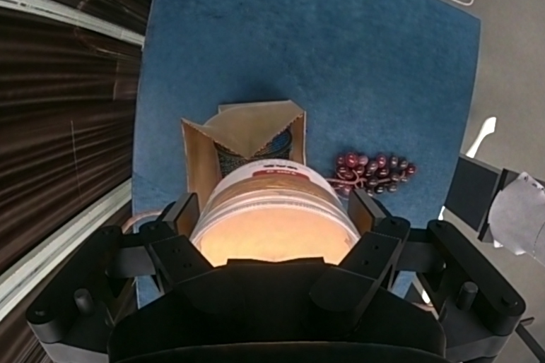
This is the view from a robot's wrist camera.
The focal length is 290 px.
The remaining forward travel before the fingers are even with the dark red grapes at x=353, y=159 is 276 millimeters.
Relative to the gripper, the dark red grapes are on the right.
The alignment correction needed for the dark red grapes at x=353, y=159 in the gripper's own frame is 126 millimeters to the right and 46 millimeters down.
